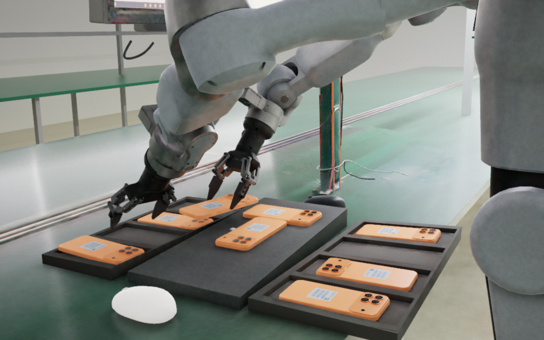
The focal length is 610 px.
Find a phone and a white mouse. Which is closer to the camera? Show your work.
Phone: pixel (299, 220), depth ≈ 127.3 cm
White mouse: pixel (142, 300), depth ≈ 92.6 cm
Compare the depths: 92.6 < 127.3
Closer to the camera: white mouse
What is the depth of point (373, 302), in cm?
93.7
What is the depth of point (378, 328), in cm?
86.1
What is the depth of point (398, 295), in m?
0.96
